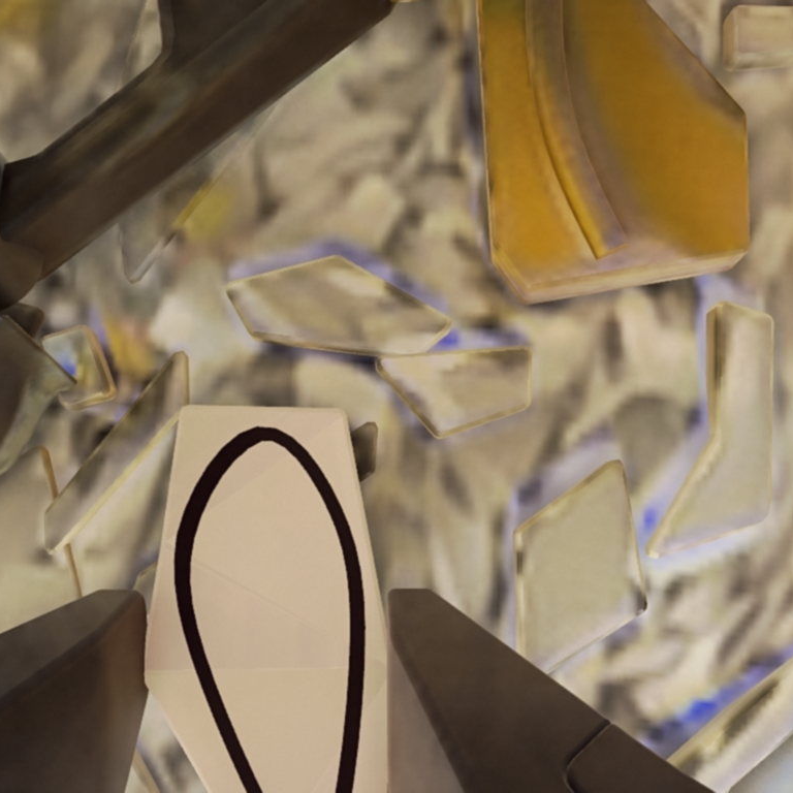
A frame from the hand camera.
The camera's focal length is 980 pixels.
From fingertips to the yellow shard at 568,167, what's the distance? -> 5.7 cm away.
